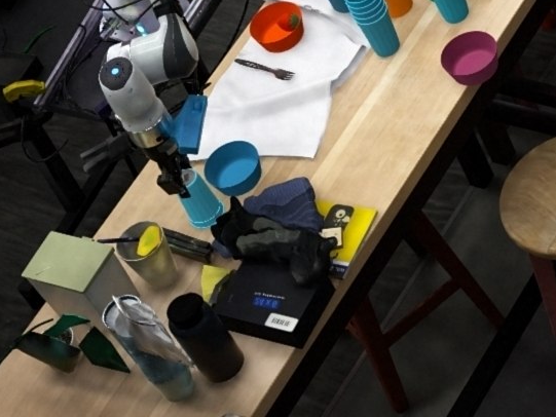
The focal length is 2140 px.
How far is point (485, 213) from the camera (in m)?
5.431
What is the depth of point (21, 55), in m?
4.848
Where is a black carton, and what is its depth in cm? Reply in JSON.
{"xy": [289, 317], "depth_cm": 399.2}
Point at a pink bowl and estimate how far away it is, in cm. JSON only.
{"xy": [478, 52], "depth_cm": 435.7}
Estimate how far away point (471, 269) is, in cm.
532.9
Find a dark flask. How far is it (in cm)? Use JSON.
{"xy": [189, 307], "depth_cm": 390.1}
